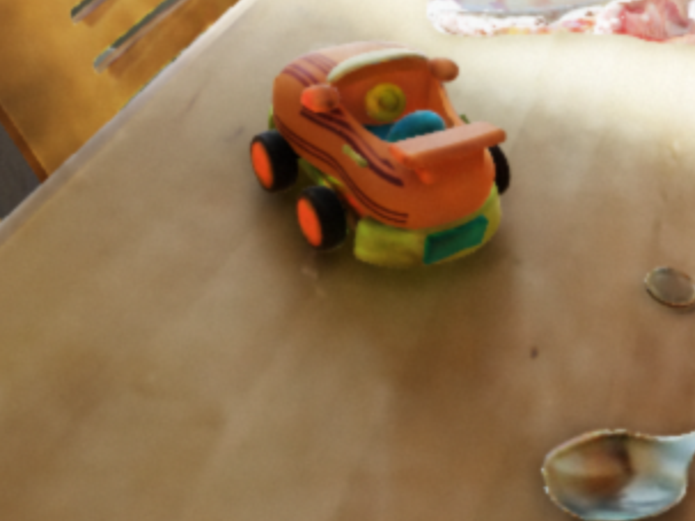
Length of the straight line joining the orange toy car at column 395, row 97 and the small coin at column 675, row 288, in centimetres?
~15.1 cm
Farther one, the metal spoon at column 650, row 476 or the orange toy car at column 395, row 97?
The orange toy car
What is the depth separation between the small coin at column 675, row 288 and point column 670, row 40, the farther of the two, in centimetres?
~15.7 cm
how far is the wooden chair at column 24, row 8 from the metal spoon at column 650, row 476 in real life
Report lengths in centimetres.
~44.7 cm
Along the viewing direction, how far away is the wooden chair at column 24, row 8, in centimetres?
~55.4 cm
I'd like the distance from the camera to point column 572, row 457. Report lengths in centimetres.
~30.2 cm
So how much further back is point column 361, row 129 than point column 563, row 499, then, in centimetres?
~8.3 cm
